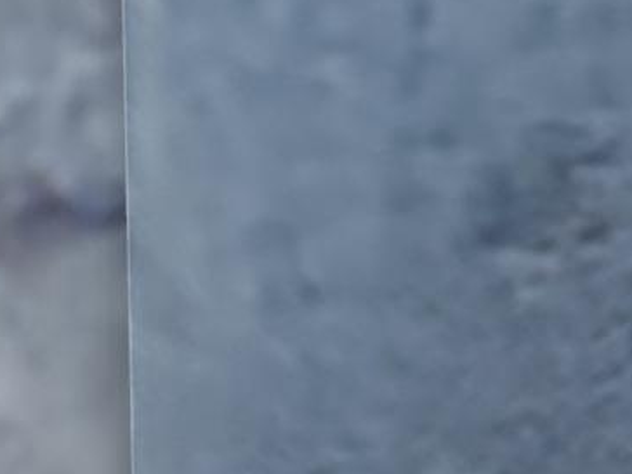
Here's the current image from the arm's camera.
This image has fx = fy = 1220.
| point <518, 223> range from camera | 6.0 in |
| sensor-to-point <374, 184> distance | 6.1 in |
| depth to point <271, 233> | 6.2 in |
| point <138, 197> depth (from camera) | 6.2 in |
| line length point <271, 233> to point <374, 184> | 0.6 in |
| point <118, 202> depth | 6.6 in |
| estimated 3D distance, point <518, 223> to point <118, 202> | 2.1 in |
